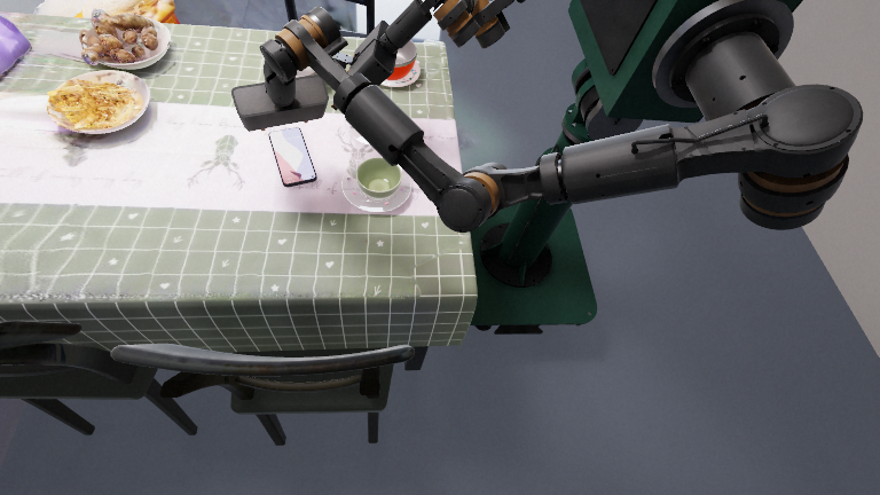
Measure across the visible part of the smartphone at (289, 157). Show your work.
True span: about 6.9 cm
Edge pixels: (276, 161), (308, 152)
Apparent span = sqrt((308 - 276)^2 + (161 - 152)^2) = 33 px
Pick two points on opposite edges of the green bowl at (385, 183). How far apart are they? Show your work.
True span: about 9.3 cm
Edge pixels: (356, 178), (402, 178)
Apparent span = 402 - 356 = 46 px
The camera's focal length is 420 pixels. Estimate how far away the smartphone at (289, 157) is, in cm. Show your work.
Distance from the camera = focal length * true span / apparent span = 420 * 6.9 / 33 = 87.8 cm
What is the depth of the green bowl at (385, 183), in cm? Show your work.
Distance from the camera = focal length * true span / apparent span = 420 * 9.3 / 46 = 84.9 cm
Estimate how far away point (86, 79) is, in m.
0.899
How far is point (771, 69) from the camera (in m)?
0.495
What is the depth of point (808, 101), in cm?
40.6
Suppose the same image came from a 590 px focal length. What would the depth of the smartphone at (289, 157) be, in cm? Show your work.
Distance from the camera = focal length * true span / apparent span = 590 * 6.9 / 33 = 123.4 cm
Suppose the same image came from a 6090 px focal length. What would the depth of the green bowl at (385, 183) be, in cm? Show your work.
Distance from the camera = focal length * true span / apparent span = 6090 * 9.3 / 46 = 1231.2 cm
